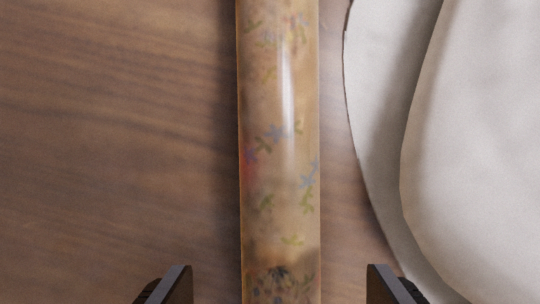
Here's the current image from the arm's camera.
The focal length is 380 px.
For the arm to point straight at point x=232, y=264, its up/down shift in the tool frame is 0.5 inches down.
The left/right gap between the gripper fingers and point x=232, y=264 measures 1.0 inches left.
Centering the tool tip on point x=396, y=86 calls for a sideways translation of 2.3 inches right.
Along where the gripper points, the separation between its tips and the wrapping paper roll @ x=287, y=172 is 0.8 inches.
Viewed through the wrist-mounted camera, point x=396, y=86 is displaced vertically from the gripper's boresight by 3.2 inches up.
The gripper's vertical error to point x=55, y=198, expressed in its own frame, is 0.9 inches up.
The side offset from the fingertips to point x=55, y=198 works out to 4.7 inches left.
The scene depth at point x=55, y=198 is 8.1 inches.
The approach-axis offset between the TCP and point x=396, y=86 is 2.1 inches.
